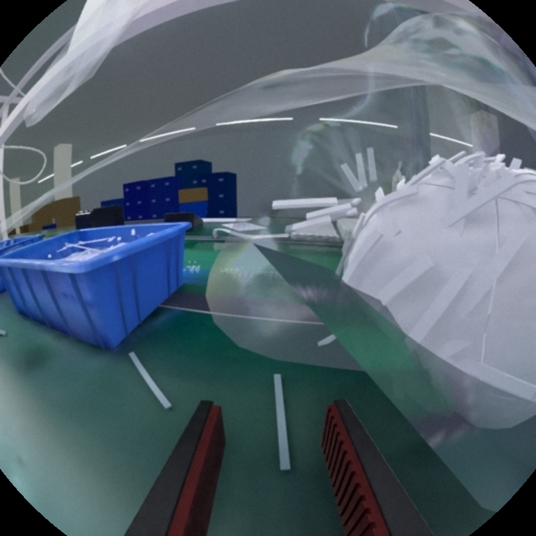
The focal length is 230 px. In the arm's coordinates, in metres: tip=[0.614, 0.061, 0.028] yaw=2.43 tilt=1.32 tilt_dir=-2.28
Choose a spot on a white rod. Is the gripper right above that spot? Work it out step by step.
White rod: pixel (281, 428)
Where the gripper would land: (272, 464)
Error right in the image ≈ 0.005 m
Error up in the image ≈ 0.022 m
Image right, in the arm's axes = (cos(yaw), sin(yaw)) = (cos(2.43), sin(2.43)) = (-0.757, 0.653)
Image up, in the arm's axes = (-sin(yaw), cos(yaw)) = (-0.653, -0.757)
Move = error right × image right + error up × image up = 0.005 × (-0.757, 0.653) + 0.022 × (-0.653, -0.757) = (-0.018, -0.013) m
Goal = tip + move = (0.614, 0.061) + (-0.018, -0.013) = (0.596, 0.048) m
Length of the move = √((-0.018)² + (-0.013)²) = 0.022 m
Lined up (within 0.02 m)? 0.022 ≥ 0.02, so no
